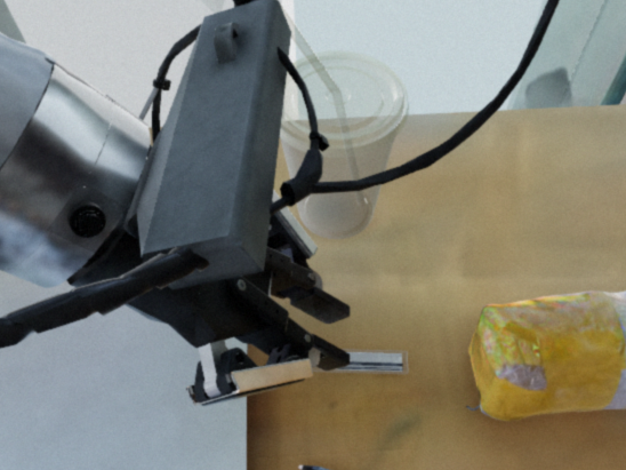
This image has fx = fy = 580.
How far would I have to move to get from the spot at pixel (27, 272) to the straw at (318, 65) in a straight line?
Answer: 8.6 inches.
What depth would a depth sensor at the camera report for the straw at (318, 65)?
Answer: 14.5 inches.
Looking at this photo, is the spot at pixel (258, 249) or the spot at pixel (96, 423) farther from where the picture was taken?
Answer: The spot at pixel (96, 423).
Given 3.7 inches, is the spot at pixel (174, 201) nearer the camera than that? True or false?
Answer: False.
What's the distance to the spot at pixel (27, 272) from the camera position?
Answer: 9.3 inches.
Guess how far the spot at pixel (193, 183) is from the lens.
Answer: 8.0 inches.
